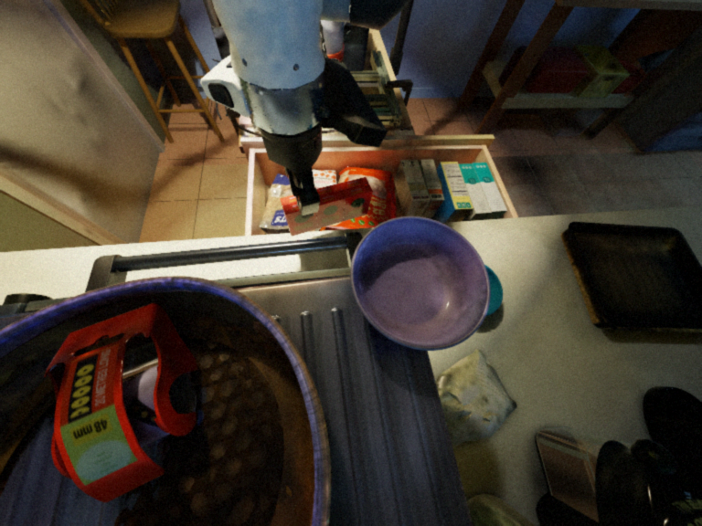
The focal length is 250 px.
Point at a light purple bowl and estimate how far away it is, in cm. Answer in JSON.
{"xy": [440, 282], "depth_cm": 24.6}
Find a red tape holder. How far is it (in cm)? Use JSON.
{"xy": [99, 443], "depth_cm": 13.2}
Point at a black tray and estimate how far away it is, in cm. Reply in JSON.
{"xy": [663, 267], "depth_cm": 58.8}
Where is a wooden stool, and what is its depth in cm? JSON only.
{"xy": [118, 26], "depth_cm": 123.2}
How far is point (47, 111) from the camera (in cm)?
101.6
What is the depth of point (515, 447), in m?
0.421
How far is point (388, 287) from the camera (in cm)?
24.1
